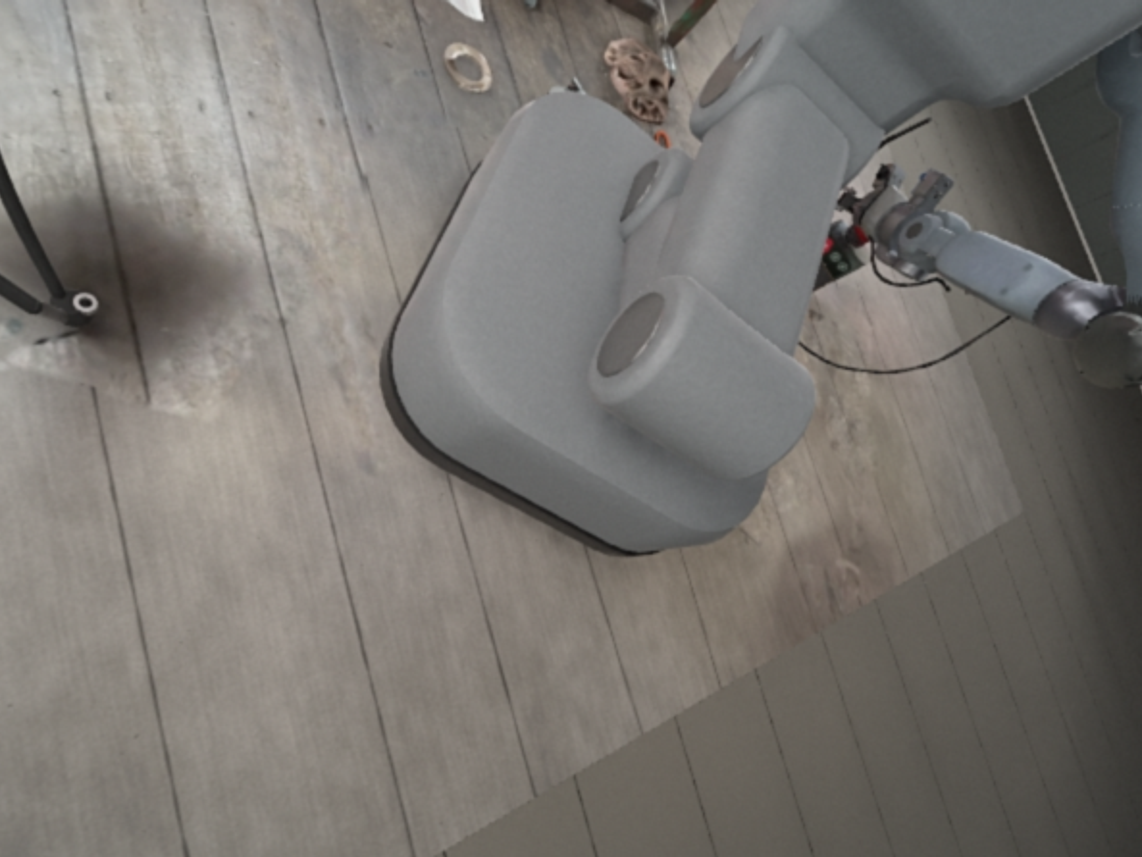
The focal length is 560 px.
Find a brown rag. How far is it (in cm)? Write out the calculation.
Position in the image: (651, 83)
Opposite edges: (623, 38), (664, 121)
Apparent span = √((664 - 623)² + (121 - 38)²) = 93 px
Actual span ≈ 20.5 cm
Depth = focal length × actual span / apparent span = 560 × 20.5 / 93 = 123.4 cm
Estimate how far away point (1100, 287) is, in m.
0.702
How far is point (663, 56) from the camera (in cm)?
135.5
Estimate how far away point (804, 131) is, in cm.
63.9
